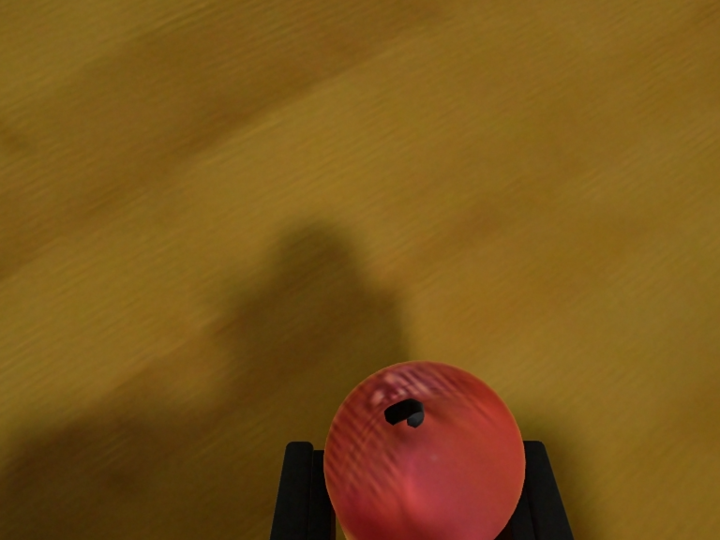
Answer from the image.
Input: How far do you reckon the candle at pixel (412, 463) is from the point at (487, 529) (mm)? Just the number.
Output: 14
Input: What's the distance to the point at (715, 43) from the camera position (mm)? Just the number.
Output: 257
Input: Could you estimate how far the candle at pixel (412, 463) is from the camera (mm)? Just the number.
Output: 90
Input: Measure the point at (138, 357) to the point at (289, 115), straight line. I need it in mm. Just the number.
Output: 87
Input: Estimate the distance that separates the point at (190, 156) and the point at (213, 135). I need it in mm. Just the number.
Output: 10
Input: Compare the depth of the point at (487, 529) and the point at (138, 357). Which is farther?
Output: point at (138, 357)
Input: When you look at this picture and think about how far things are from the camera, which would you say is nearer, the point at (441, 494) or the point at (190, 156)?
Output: point at (441, 494)
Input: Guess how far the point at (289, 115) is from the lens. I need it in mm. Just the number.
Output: 246
